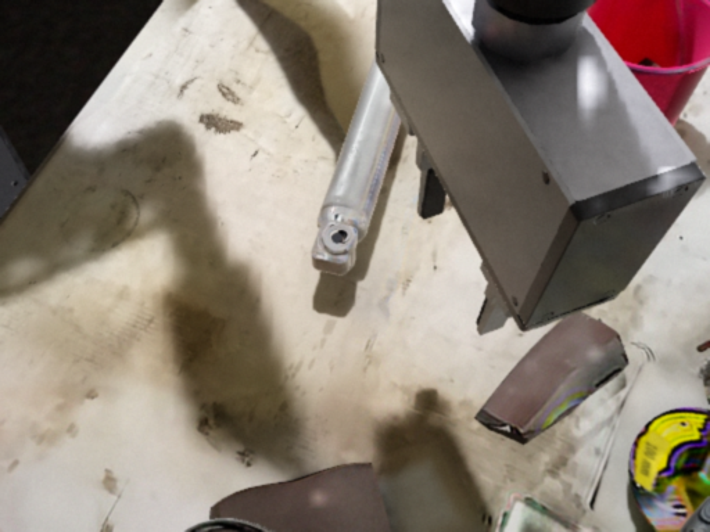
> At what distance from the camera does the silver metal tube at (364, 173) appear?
Roughly 0.526 m
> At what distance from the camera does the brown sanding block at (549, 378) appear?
Roughly 0.488 m
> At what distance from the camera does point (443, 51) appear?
Roughly 0.265 m
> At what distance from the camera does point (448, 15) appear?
Roughly 0.250 m
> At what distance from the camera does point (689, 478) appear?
Roughly 0.450 m
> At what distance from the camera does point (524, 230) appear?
Roughly 0.247 m
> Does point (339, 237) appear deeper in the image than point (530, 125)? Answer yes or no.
Yes
